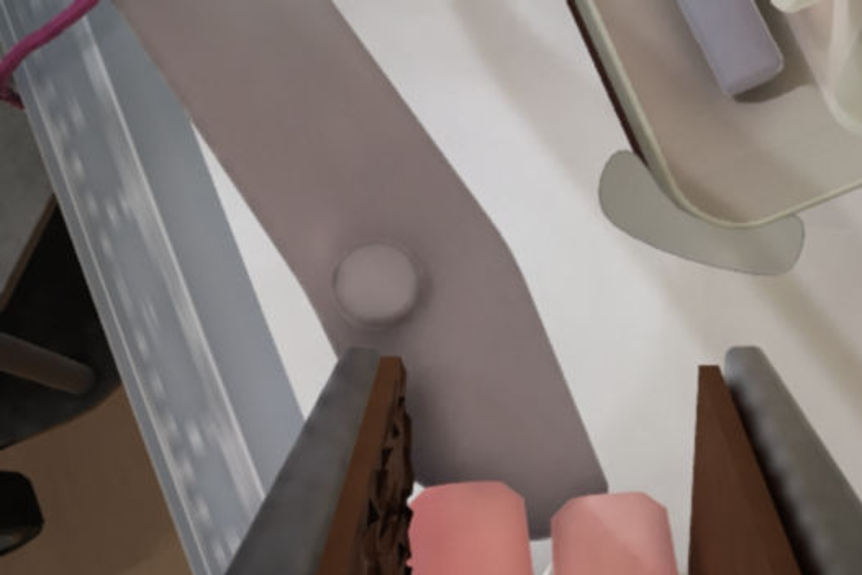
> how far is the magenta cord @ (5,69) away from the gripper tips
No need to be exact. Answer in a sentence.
The Euclidean distance from the gripper fingertips to the magenta cord @ (5,69) is 0.19m.
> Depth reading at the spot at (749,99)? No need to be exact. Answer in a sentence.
Along the camera's viewing axis, the spot at (749,99) is 0.25m out.
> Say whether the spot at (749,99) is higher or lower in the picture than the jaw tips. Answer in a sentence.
The spot at (749,99) is higher in the picture.
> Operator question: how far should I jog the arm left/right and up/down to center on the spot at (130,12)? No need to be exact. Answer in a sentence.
The planar move that aligns the end effector with the spot at (130,12) is 0.05m left and 0.04m up.
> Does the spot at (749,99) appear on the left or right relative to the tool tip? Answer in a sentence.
The spot at (749,99) is positioned to the gripper's right.
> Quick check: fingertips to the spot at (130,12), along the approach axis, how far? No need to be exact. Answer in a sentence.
Along where the gripper points, the separation between its tips and the spot at (130,12) is 0.03m.
